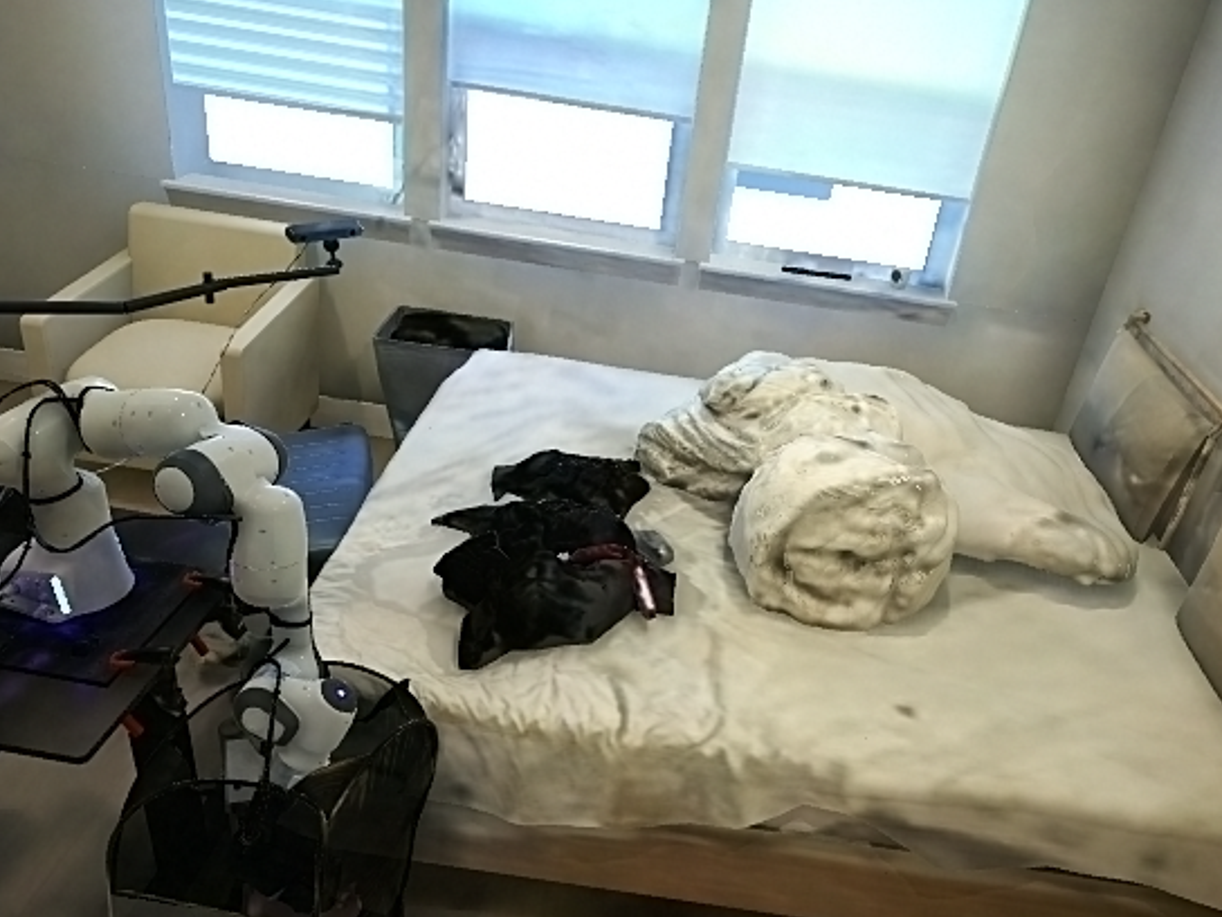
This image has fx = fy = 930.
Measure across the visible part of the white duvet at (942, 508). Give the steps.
Real size ≈ 127.4 cm
Endpoints: (642, 471), (1127, 532)
Apparent size = √((1127 - 642)² + (532 - 471)²) = 489 px
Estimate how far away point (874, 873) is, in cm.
183.0
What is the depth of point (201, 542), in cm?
189.6
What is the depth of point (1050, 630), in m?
2.169
